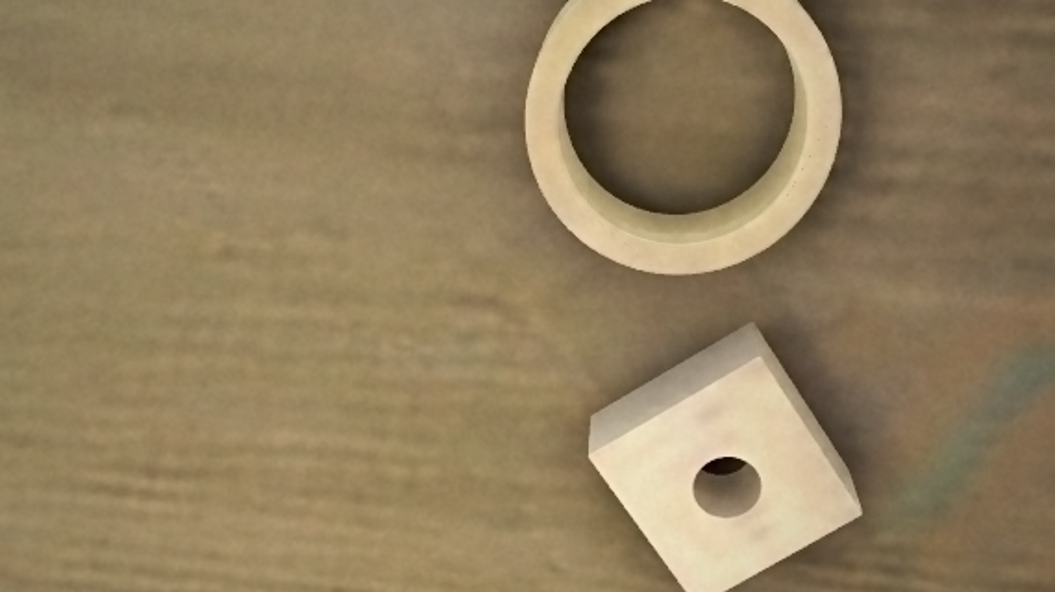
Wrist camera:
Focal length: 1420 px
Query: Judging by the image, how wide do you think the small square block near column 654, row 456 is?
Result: 3.0 centimeters
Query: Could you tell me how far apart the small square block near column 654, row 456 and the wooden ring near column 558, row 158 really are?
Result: 4.5 centimeters
